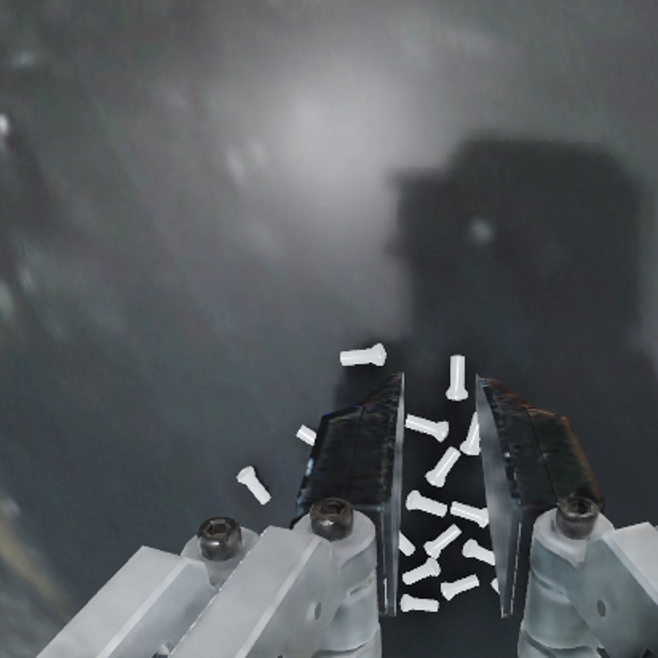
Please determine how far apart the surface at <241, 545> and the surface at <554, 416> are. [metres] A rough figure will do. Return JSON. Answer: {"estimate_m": 0.06}
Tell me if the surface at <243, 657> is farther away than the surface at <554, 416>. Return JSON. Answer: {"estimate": false}
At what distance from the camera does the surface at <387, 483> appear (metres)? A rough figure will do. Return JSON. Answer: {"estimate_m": 0.08}
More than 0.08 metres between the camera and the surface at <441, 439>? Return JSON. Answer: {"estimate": true}
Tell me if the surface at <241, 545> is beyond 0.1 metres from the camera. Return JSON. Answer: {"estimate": false}
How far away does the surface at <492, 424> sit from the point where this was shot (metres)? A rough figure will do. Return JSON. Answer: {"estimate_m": 0.10}
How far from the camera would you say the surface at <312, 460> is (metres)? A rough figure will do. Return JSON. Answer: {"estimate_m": 0.09}
